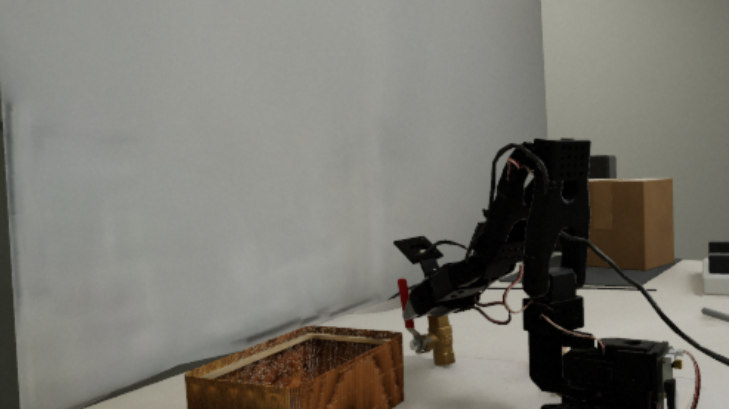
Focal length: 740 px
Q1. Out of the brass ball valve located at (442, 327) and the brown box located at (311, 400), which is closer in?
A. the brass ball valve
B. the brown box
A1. B

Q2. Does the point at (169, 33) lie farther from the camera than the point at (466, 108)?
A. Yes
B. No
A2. B

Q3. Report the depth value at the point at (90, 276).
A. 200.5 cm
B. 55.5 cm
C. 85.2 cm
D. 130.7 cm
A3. C

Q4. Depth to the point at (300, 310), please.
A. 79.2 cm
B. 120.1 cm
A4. B

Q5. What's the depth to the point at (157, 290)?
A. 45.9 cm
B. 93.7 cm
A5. B

